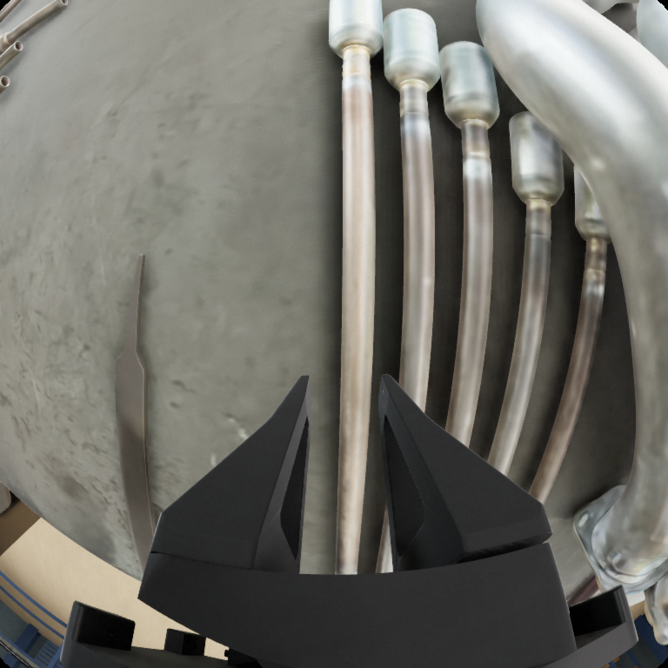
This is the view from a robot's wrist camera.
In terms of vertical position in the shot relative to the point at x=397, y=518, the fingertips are further up.
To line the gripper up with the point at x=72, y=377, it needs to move 167 millimetres to the left.
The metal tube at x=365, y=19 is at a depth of 96 millimetres.
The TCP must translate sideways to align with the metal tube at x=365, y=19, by 10 millimetres to the right.
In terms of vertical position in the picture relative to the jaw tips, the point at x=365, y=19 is further up.
